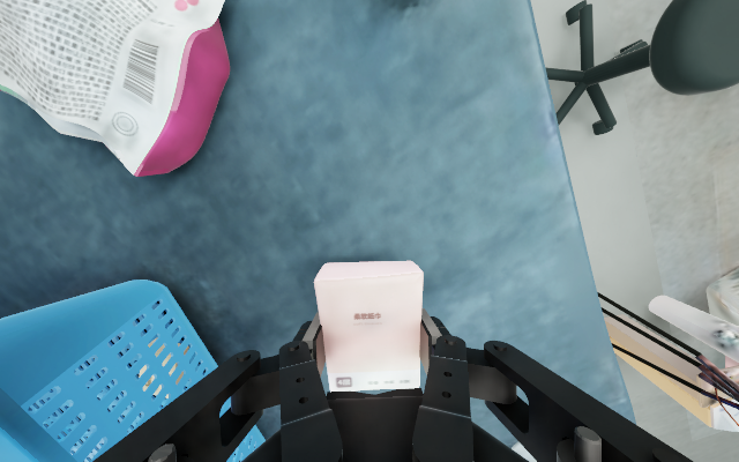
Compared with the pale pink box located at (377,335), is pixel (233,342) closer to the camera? no
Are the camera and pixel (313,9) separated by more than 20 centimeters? no
